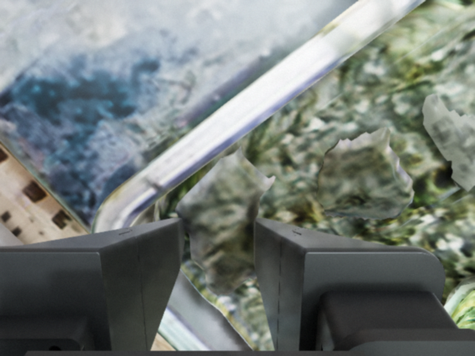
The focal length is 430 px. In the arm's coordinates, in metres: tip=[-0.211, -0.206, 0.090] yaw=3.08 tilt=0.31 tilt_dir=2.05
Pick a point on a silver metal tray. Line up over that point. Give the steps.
Silver metal tray: pixel (352, 33)
Where the gripper would land: (207, 157)
Error right in the picture ≈ 0.053 m
Error up in the picture ≈ 0.060 m
Picture right, in the arm's axes = (cos(yaw), sin(yaw)) = (cos(3.08), sin(3.08)) = (-0.998, 0.062)
Picture up, in the arm's axes = (-sin(yaw), cos(yaw)) = (-0.062, -0.998)
Move = error right × picture right + error up × picture up = 0.053 × (-0.998, 0.062) + 0.060 × (-0.062, -0.998) = (-0.057, -0.057) m
Target = tip + move = (-0.211, -0.206) + (-0.057, -0.057) = (-0.268, -0.263) m
Distance to move = √((-0.057)² + (-0.057)²) = 0.081 m
Lined up already (within 0.02 m)? 0.081 ≥ 0.02, so no
